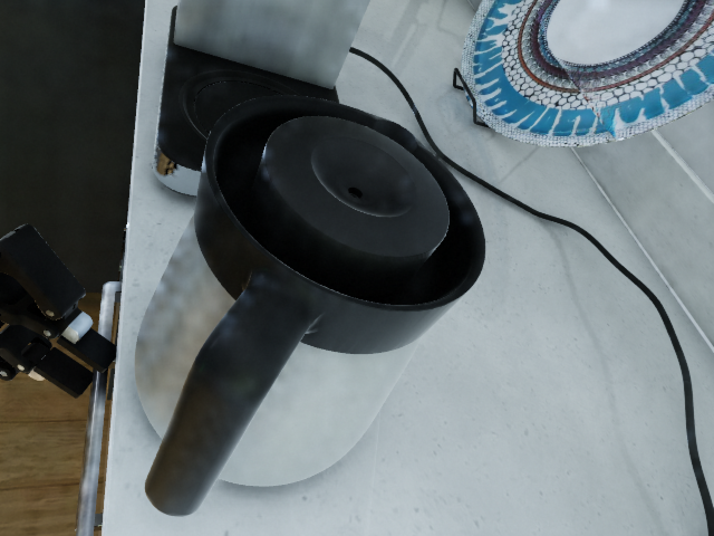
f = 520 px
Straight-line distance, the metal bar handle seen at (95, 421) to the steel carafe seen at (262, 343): 25 centimetres.
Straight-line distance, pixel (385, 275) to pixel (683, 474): 41 centimetres.
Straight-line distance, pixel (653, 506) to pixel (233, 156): 42 centimetres.
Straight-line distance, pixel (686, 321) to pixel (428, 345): 39 centimetres.
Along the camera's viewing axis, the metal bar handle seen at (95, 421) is 36 centimetres out.
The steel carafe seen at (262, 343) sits 17 centimetres from the camera.
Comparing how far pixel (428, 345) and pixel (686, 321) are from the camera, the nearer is pixel (428, 345).
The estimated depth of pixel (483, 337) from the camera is 46 centimetres.
